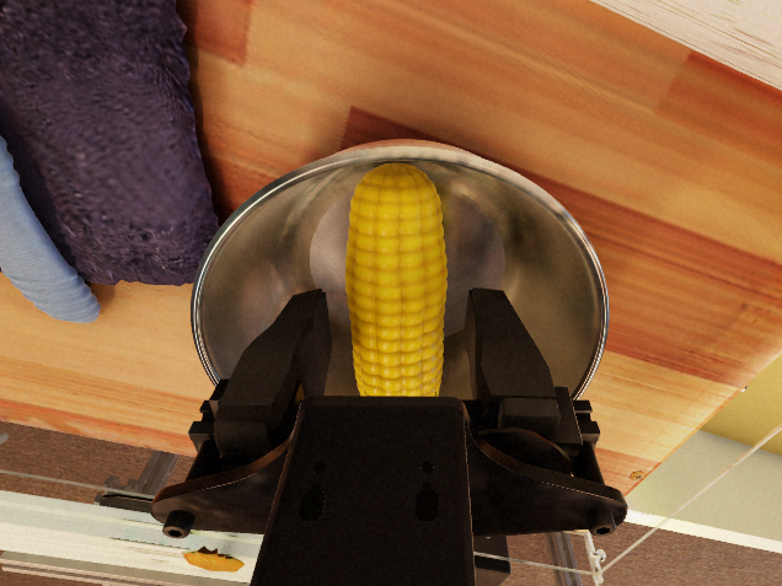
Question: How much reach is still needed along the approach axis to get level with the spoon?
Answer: 6mm

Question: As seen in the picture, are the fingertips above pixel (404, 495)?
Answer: Yes

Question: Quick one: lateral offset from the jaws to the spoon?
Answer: Left: 113mm

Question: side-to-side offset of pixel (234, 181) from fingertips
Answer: Left: 55mm

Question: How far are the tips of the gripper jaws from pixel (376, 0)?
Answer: 92mm

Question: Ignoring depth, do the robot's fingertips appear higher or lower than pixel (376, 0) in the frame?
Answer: Lower

